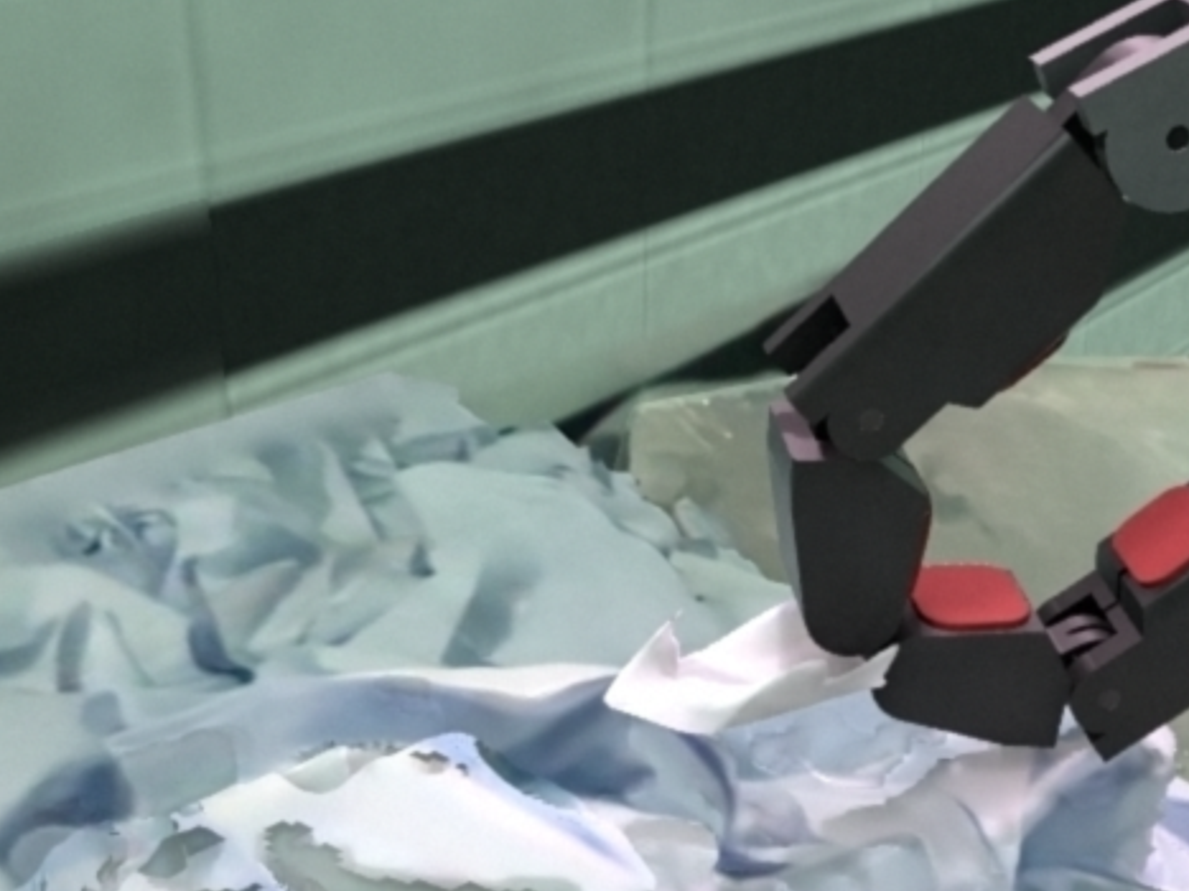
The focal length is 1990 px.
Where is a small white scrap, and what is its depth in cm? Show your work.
Position in the image: (729, 693)
Opposite edges: (616, 679), (895, 653)
Apparent size = √((895 - 616)² + (679 - 653)²) = 280 px
Real size ≈ 7.0 cm
Depth = focal length · real size / apparent size = 1990 · 7.0 / 280 = 49.8 cm
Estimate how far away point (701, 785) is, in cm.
53.9
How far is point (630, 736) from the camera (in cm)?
53.2
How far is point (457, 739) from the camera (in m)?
0.470
